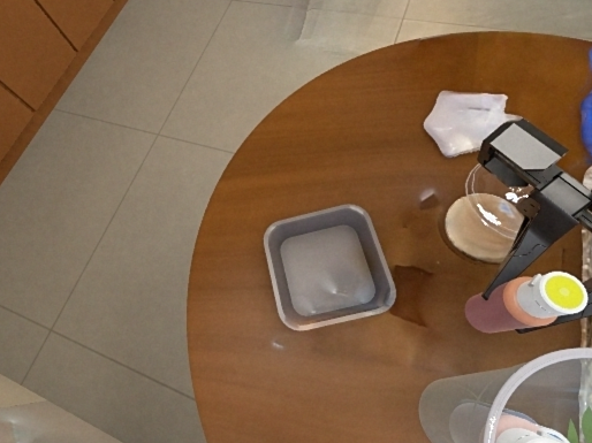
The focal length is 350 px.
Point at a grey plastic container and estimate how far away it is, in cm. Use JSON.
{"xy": [328, 254], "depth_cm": 34.5}
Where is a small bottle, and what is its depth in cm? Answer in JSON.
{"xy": [502, 308], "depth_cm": 22.1}
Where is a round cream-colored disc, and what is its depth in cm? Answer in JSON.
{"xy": [462, 236], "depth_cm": 32.9}
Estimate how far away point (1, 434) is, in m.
0.800
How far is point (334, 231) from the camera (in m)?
0.354
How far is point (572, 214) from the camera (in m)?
0.215
